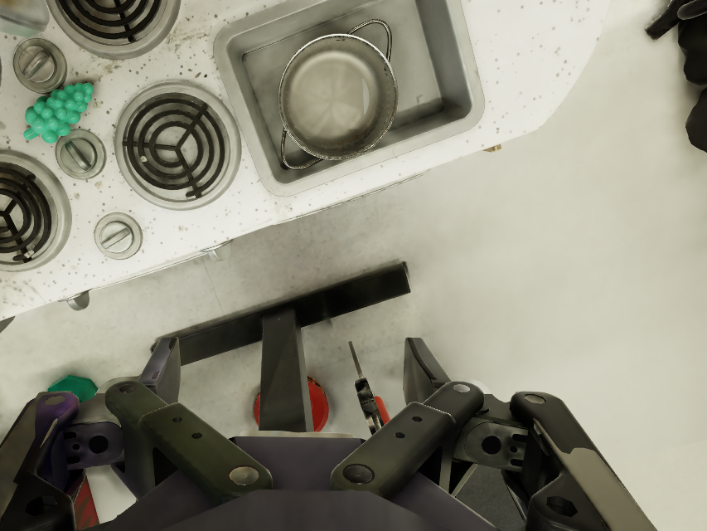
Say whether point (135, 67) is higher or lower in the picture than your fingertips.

Higher

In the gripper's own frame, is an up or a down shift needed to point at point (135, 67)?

Up

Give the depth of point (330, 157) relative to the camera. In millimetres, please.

Approx. 589 mm

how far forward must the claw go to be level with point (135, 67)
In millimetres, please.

Approx. 390 mm

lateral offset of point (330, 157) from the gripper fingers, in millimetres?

Right by 49 mm

